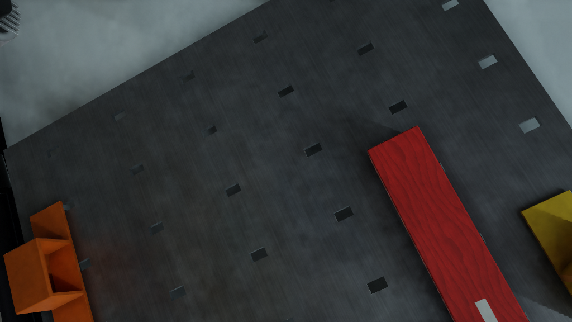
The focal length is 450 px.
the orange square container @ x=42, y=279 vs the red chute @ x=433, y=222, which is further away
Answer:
orange square container
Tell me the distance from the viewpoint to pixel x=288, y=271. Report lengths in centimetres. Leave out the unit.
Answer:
30.3
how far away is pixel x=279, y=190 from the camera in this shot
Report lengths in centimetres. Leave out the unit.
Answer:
31.7
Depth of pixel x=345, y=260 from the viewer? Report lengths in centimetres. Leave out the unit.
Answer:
29.5
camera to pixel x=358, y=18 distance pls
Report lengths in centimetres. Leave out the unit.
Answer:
33.0
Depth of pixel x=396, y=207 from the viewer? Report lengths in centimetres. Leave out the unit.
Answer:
26.6
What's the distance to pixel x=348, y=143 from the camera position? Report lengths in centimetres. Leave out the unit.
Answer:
31.2
